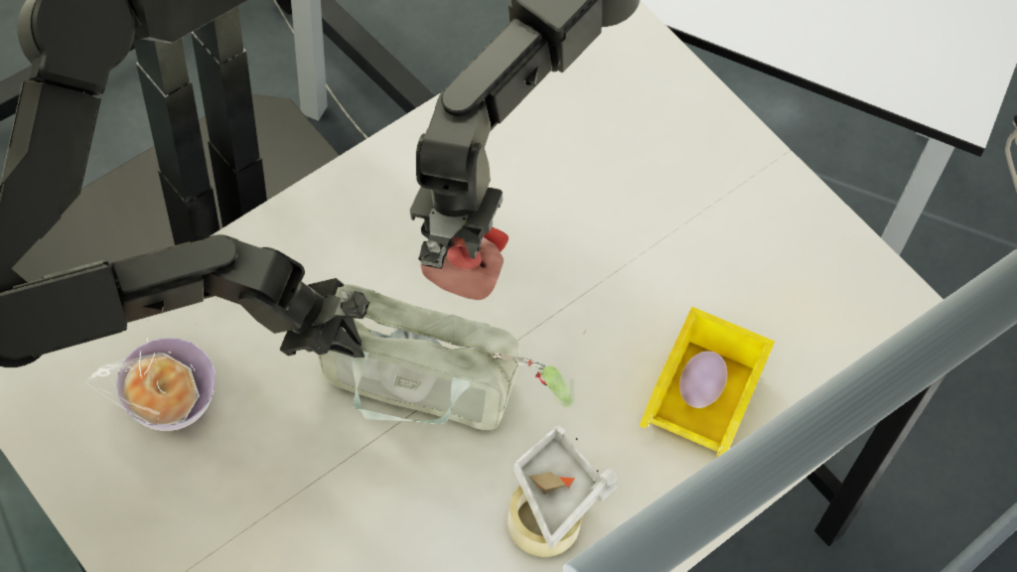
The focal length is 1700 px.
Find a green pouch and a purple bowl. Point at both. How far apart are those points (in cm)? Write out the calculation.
Green pouch: at (474, 373), depth: about 219.5 cm
Purple bowl: at (164, 346), depth: about 230.6 cm
Difference across the image: about 42.3 cm
Depth difference = 230.6 - 219.5 = 11.1 cm
Straight-line distance = sqrt(difference across the image^2 + depth difference^2) = sqrt(42.3^2 + 11.1^2) = 43.7 cm
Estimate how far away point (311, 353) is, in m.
2.369
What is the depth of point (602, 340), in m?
2.404
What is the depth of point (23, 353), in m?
1.993
